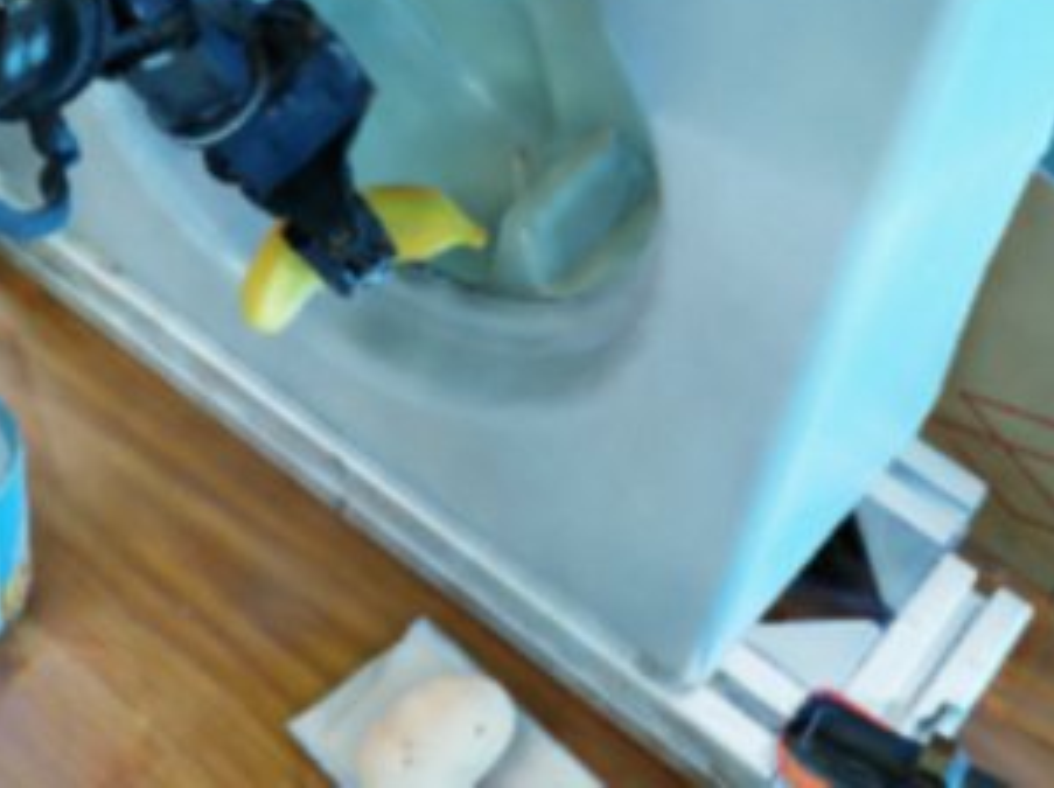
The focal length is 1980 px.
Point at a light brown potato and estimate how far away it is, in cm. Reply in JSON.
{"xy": [456, 747], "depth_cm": 69.0}
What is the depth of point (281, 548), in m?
0.78
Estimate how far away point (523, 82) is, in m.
0.78
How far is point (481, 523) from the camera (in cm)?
73.6
